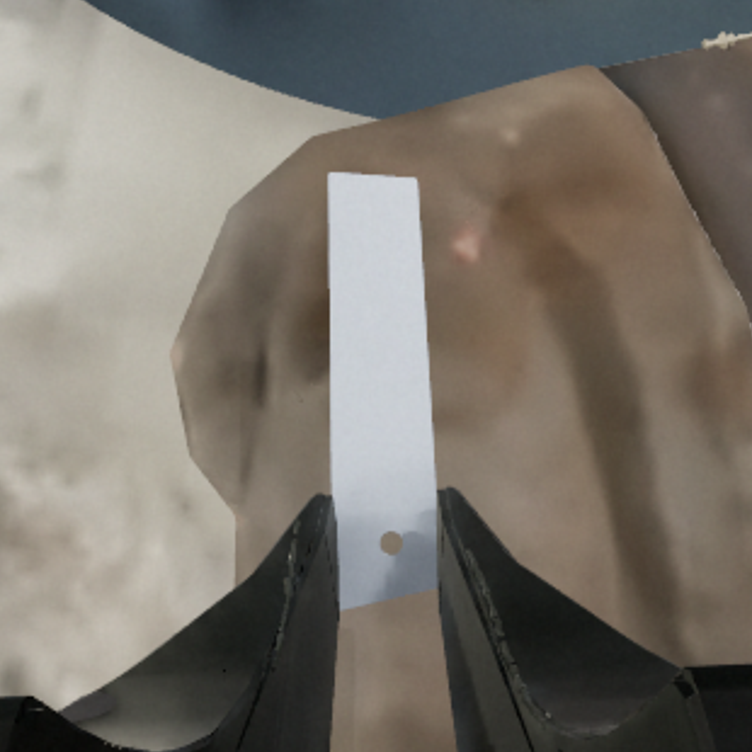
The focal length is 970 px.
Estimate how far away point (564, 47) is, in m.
0.596
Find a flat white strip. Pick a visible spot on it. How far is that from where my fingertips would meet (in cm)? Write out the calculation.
Where the fingertips would meet: at (382, 482), depth: about 14.4 cm
Flat white strip: at (394, 328), depth: about 15.8 cm
Ahead = object depth - fingertip depth = 15.8 - 14.4 = 1.4 cm
Right of the fingertips: about 0.1 cm
Down from the fingertips: about -2.3 cm
Straight-line distance = sqrt(ahead^2 + right^2 + down^2) = sqrt(1.4^2 + 0.1^2 + (-2.3)^2) = 2.7 cm
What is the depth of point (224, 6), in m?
0.638
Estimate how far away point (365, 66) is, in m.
0.631
